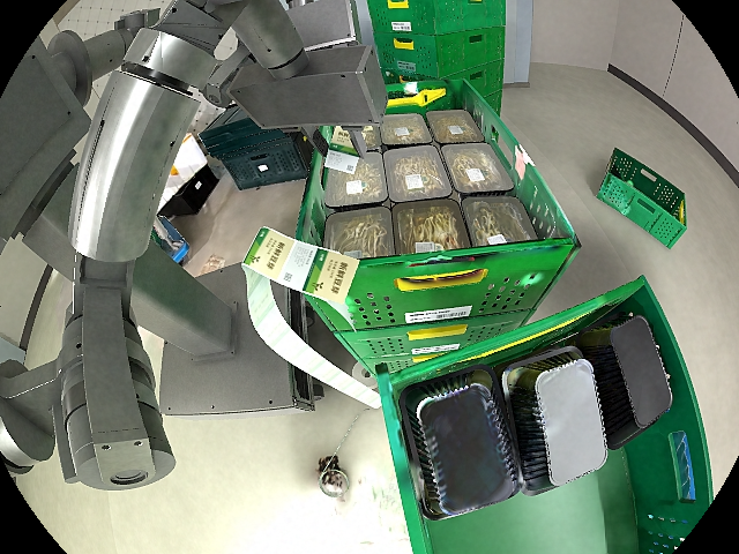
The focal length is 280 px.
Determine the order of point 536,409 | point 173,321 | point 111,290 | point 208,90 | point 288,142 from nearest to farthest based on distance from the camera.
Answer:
point 111,290 < point 536,409 < point 208,90 < point 173,321 < point 288,142

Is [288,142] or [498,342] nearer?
[498,342]

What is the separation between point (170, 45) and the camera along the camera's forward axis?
8.6 cm

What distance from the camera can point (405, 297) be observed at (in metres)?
0.414

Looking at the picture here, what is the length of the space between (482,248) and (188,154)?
2194 mm

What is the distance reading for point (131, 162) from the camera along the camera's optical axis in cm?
10.9

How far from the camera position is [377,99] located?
0.247m

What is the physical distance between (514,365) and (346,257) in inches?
9.75

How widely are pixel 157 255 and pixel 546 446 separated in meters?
0.782

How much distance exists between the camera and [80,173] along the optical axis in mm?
97

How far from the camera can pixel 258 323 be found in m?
0.474

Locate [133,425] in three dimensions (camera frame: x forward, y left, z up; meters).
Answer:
(0.098, 0.125, -0.079)

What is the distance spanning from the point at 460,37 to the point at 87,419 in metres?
1.488

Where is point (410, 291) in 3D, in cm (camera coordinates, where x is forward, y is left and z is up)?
(39.9, -5.8, -2.1)

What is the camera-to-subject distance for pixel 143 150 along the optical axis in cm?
11.2

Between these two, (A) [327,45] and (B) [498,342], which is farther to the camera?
(A) [327,45]

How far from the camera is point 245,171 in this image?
175.0 cm

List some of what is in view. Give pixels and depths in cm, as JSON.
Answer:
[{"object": "black plastic tray", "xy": [549, 419], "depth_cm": 23.3}]
